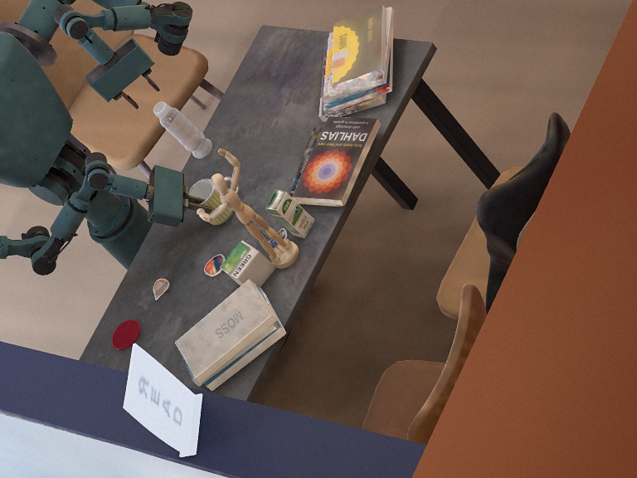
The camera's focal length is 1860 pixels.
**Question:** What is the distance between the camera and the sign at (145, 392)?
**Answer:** 11.7 ft.

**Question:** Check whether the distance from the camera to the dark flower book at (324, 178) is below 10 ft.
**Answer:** No.

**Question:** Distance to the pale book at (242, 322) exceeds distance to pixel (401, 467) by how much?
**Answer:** 3.0 ft.

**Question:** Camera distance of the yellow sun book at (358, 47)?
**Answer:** 14.9 ft.

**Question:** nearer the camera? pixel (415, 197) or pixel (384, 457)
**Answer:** Pixel (384, 457).

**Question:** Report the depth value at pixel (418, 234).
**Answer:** 17.4 ft.

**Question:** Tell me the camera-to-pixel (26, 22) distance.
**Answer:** 15.3 ft.

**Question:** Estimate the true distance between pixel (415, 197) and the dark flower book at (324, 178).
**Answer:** 3.2 ft.

